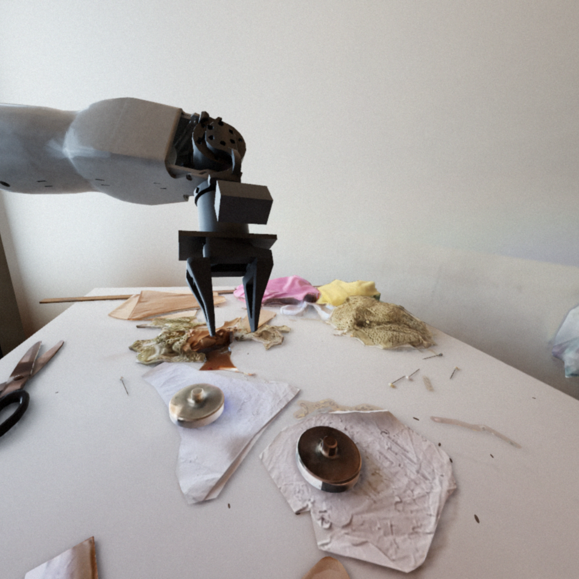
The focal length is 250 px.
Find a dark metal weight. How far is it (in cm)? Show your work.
Position in the image: (319, 453)
Opposite edges: (295, 459), (361, 459)
Size in the image = 361 − 295 = 66 px
Physical size ≈ 6.9 cm
Distance from the camera = focal length × physical size / size in the image = 250 × 6.9 / 66 = 26.1 cm
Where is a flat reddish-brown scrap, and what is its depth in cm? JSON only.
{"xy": [219, 357], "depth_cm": 45.5}
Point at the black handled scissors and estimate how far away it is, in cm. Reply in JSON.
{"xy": [15, 388], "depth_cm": 33.7}
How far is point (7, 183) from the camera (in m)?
0.327
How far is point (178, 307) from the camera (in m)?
0.651
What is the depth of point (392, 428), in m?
0.325
